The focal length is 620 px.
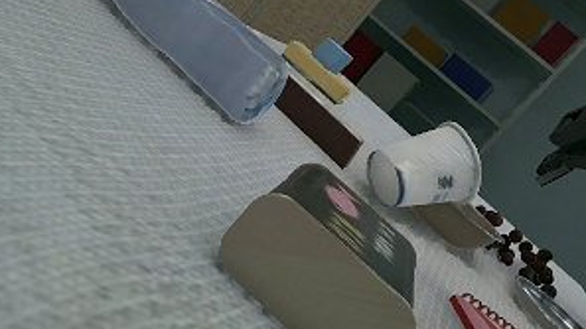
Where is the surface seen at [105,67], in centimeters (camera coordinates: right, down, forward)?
(-10.7, -5.5, 35.1)

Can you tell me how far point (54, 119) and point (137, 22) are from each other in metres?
0.216

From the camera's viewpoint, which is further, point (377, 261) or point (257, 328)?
point (377, 261)

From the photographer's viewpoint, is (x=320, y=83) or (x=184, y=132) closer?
(x=184, y=132)

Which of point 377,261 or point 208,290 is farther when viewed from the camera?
point 377,261

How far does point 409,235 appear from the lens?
0.552 m

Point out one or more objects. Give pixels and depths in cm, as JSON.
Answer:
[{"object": "translucent plastic bottle", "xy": [176, 8], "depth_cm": 43.9}, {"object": "white paper cup", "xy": [401, 174], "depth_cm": 53.5}, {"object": "long dark red box", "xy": [294, 107], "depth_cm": 58.8}, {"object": "rounded rectangular tin", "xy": [328, 251], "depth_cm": 24.7}, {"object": "blue block", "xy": [332, 56], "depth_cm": 91.1}]

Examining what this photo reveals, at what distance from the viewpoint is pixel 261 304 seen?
256mm

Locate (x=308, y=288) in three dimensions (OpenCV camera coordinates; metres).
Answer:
(0.006, 0.050, 0.250)

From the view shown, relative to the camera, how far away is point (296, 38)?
1.686m

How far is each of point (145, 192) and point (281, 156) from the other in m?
0.208

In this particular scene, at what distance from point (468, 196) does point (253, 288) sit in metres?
0.366

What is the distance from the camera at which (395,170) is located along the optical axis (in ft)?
1.755

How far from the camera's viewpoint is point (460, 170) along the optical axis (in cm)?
55.4

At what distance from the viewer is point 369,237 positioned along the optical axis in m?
0.288

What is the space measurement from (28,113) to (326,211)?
130 mm

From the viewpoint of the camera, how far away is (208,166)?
340 mm

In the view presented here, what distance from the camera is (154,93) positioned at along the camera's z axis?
37.6 cm
